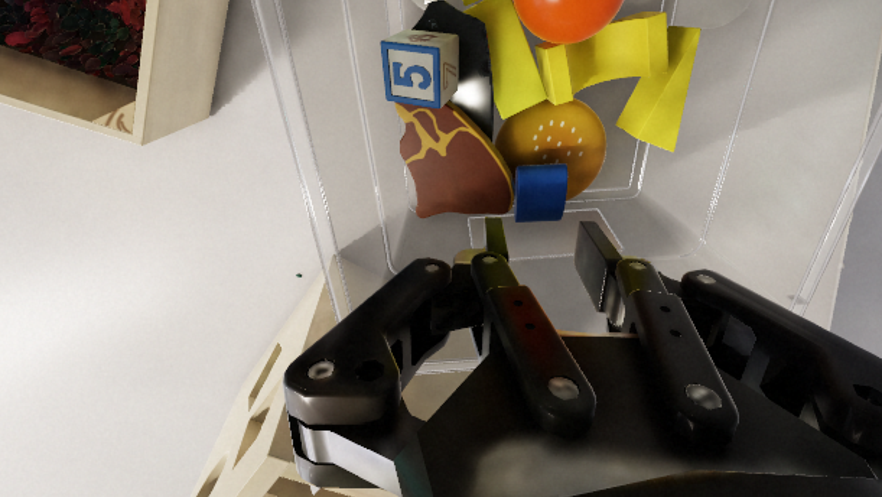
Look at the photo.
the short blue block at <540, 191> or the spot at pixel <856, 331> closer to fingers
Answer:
The short blue block at <540, 191>.
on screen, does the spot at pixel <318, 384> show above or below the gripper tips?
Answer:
Below.
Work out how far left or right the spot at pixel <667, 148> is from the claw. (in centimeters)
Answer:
Right by 8.1 cm.
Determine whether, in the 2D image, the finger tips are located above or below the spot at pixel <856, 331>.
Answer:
Above.
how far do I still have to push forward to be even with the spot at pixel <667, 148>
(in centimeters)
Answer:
About 6.3 cm.
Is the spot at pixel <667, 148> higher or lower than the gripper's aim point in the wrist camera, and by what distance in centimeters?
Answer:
Up by 2.8 cm.
